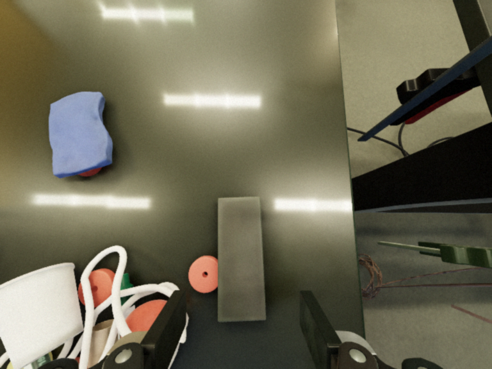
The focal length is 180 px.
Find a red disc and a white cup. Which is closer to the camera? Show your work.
Red disc: at (207, 264), depth: about 20.1 cm
White cup: at (41, 323), depth: about 15.4 cm
Depths: 15.4 < 20.1
Answer: white cup
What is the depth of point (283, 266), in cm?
21.2
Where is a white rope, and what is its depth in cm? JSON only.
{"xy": [84, 280], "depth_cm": 18.7}
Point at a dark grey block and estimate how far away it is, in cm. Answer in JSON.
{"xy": [236, 225], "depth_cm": 19.5}
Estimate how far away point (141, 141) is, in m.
0.24
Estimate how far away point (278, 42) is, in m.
0.28
